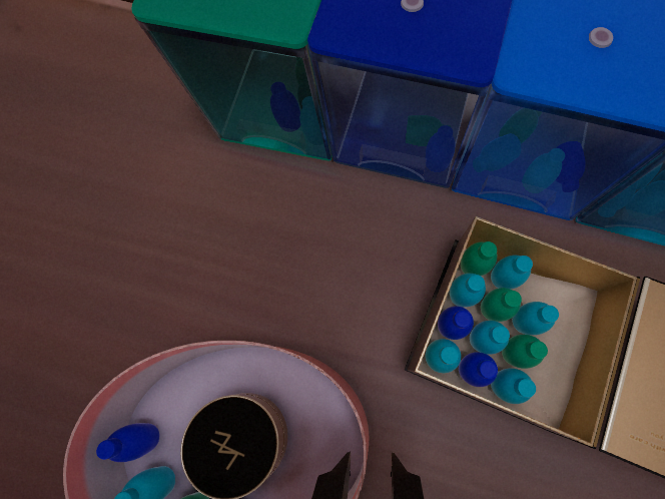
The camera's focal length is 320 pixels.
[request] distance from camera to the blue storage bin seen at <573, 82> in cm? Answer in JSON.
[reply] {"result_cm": 19.3}
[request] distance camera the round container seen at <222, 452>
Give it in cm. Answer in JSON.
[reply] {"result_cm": 22.6}
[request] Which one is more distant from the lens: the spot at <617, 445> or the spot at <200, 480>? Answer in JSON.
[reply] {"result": "spot at <200, 480>"}
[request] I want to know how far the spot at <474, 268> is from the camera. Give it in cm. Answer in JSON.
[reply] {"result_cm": 24.4}
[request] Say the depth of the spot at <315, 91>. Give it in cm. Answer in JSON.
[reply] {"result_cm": 26.7}
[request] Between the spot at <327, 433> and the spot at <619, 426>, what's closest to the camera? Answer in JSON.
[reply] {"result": "spot at <619, 426>"}
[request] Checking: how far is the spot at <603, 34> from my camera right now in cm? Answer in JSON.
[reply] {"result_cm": 20.1}
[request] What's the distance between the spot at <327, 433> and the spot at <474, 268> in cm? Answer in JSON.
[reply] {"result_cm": 18.3}
